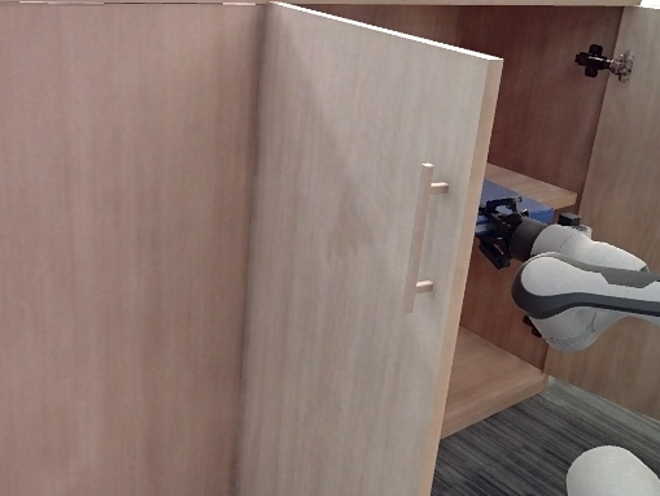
(1) Find the distance between the cabinet door at <418, 131> and pixel <512, 70>.
(A) 4.517 meters
(B) 1.109 meters
(C) 2.238 meters
Solution: B
(2) Check which of the cabinet door at <418, 131> and pixel <139, 236> is farther from the camera.
(A) pixel <139, 236>
(B) the cabinet door at <418, 131>
Solution: A
(3) Tell me the distance from the viewpoint to pixel <512, 70>.
(A) 4.906 meters
(B) 1.755 meters
(C) 8.200 meters
(D) 2.935 meters
Solution: B
(4) What's the distance to pixel <611, 327> from the camera position?
(A) 1.706 meters
(B) 8.041 meters
(C) 3.704 meters
Solution: A
